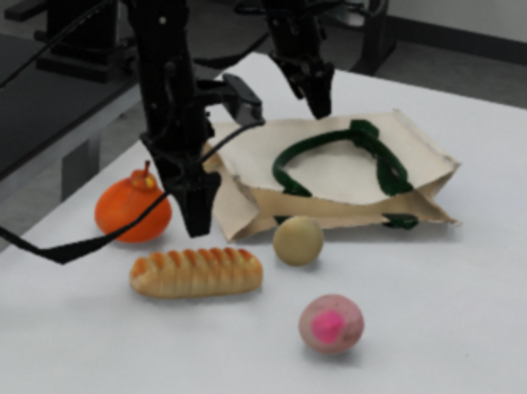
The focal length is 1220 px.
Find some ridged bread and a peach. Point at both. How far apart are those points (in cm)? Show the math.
Ridged bread: at (156, 270), depth ≈ 131.4 cm
Peach: at (327, 320), depth ≈ 123.6 cm
Gap across the image ≈ 19.0 cm
Depth gap = 131.4 - 123.6 = 7.8 cm
Total distance = √(gap across the image² + depth gap²) = √(19.0² + 7.8²) = 20.5 cm
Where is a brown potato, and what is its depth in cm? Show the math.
Position in the image: (292, 248)
Edge pixels: (273, 241), (323, 241)
Apparent size = 323 - 273 = 50 px
Real size ≈ 5.9 cm
Distance from the camera = focal length × real size / apparent size = 1220 × 5.9 / 50 = 144.0 cm
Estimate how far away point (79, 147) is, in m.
1.65
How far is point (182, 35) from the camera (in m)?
1.20
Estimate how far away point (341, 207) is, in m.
1.57
